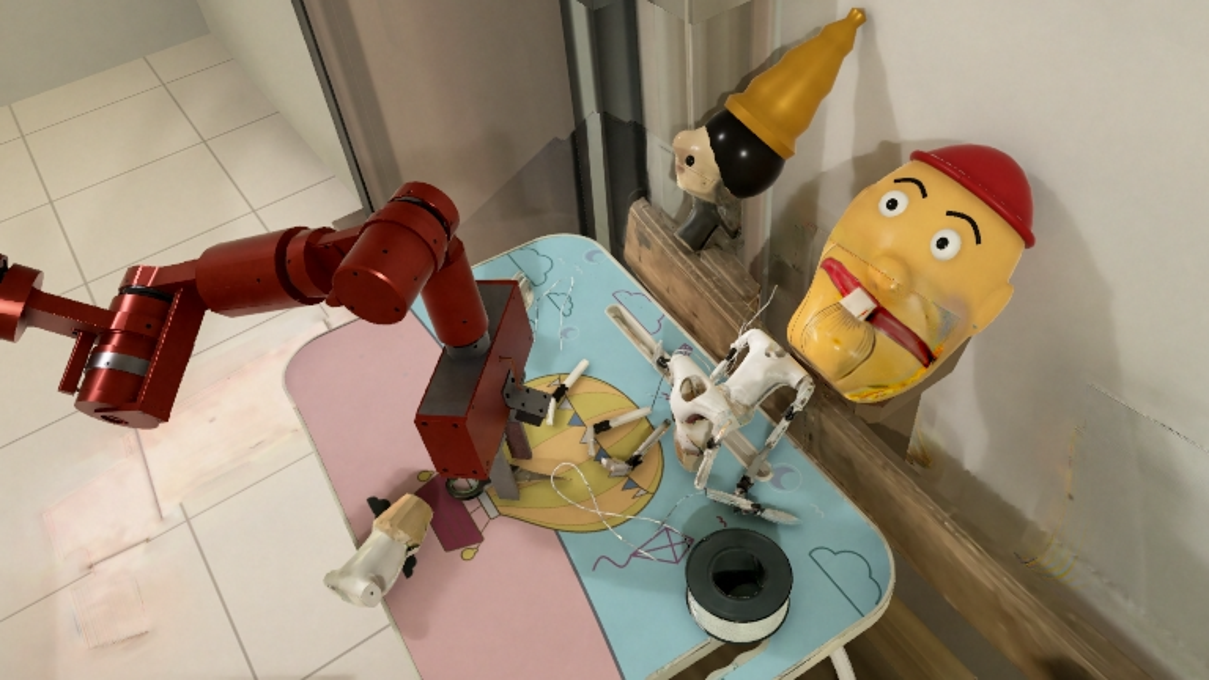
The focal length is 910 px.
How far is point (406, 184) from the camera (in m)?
0.646
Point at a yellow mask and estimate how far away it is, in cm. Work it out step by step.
Location: (887, 337)
Edges: (814, 368), (1018, 164)
Size in pixels = √((1018 - 814)² + (368 - 164)²) = 288 px
Real size ≈ 24.9 cm
Distance = focal length · real size / size in pixels = 910 · 24.9 / 288 = 78.7 cm
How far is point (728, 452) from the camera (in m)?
0.878
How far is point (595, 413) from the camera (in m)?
0.926
